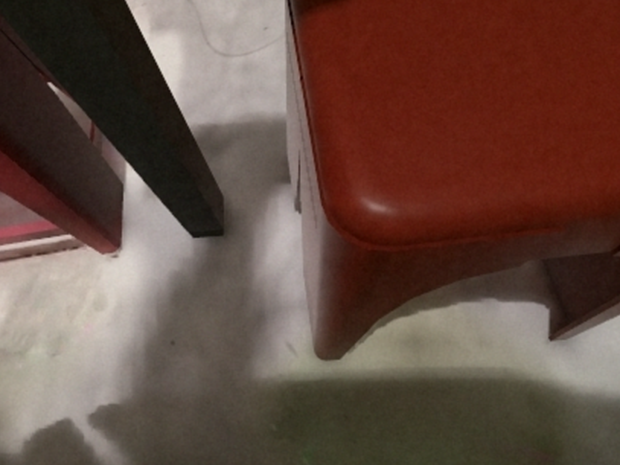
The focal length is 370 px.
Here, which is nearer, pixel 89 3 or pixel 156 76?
pixel 89 3

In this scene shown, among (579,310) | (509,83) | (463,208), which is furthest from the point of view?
(579,310)

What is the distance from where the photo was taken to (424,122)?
6.57 inches

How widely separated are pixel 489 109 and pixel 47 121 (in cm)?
36.0

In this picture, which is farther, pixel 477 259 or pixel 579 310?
pixel 579 310

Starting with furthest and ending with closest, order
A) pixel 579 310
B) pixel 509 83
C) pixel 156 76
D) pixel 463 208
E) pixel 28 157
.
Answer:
pixel 579 310, pixel 28 157, pixel 156 76, pixel 509 83, pixel 463 208

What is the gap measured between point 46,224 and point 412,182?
379 millimetres

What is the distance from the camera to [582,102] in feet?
0.554

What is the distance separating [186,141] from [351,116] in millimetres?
172

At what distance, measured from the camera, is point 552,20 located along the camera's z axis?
0.187 metres

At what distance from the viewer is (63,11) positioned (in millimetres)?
153

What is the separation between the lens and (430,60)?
18.0 cm

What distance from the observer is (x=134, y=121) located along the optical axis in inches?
8.87

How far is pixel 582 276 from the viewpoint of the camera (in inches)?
14.06

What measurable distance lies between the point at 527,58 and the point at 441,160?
0.066 meters

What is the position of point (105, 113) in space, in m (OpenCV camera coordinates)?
(-0.132, -0.077, 0.215)

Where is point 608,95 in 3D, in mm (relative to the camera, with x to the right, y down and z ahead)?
(118, -56, 170)

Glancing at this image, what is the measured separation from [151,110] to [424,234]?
7.00 inches

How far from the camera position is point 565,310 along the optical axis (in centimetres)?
38.6

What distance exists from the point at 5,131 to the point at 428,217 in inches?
12.56

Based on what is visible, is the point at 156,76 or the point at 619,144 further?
the point at 156,76

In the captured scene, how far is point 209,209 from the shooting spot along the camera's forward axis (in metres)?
0.354

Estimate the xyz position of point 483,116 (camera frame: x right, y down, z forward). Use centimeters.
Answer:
(7.0, -4.9, 16.7)
